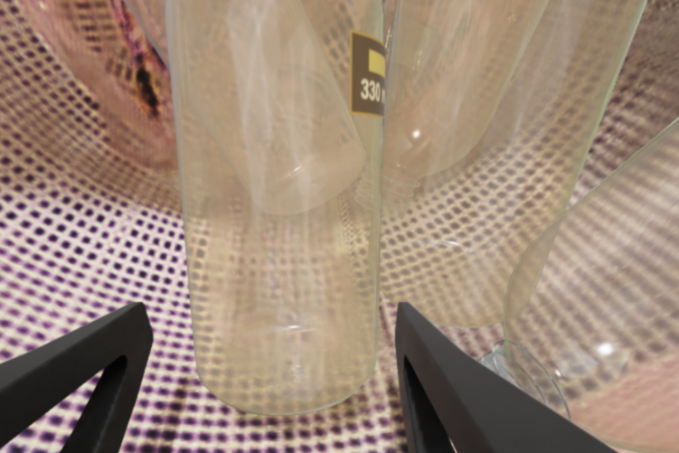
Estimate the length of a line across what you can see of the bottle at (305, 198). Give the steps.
Physical span ≈ 5.6 cm
Edges: (181, 198), (381, 198)
Span in the image = 381 - 181 = 200 px
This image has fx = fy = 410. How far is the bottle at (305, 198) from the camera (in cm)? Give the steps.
Depth = focal length × physical span / span in the image = 410 × 5.6 / 200 = 11.5 cm
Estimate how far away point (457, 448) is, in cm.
6.6
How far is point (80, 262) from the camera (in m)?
0.170
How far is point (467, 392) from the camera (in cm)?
6.6
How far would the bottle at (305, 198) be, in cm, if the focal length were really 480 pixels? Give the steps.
Depth = focal length × physical span / span in the image = 480 × 5.6 / 200 = 13.4 cm
